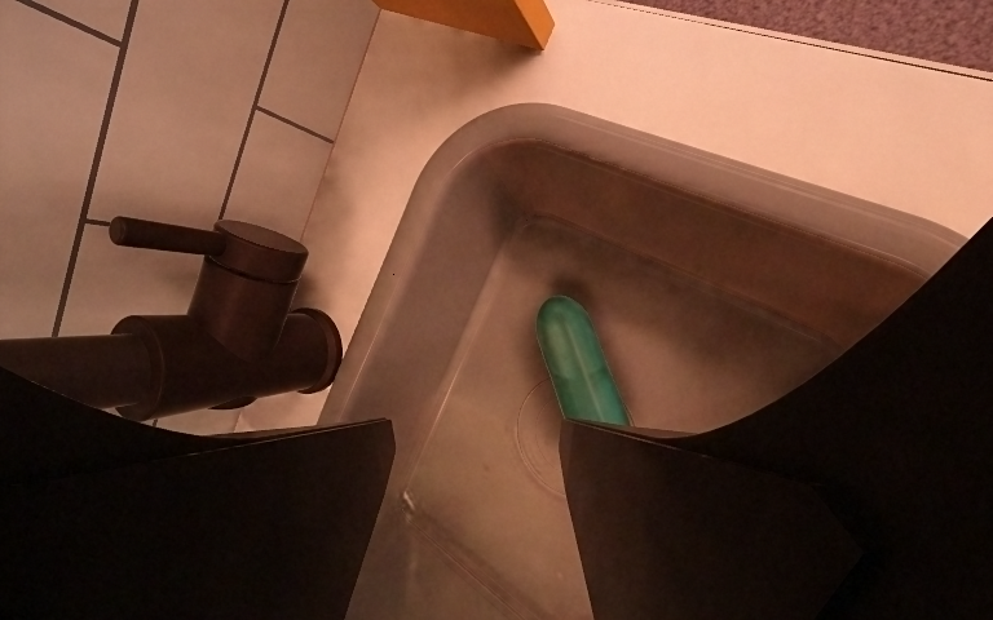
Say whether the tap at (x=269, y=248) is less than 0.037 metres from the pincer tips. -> No.
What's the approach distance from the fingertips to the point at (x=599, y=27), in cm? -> 7.8 centimetres.
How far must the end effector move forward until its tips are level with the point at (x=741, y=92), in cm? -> 4.9 centimetres.
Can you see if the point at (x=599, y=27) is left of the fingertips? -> No.
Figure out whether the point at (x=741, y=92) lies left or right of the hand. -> Right.
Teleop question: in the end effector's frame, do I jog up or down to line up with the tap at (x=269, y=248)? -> Up.
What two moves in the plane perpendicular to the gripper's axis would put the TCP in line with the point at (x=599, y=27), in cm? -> 3.8 centimetres to the right, then 9.5 centimetres up.
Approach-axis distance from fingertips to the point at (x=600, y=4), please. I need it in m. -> 0.081 metres.
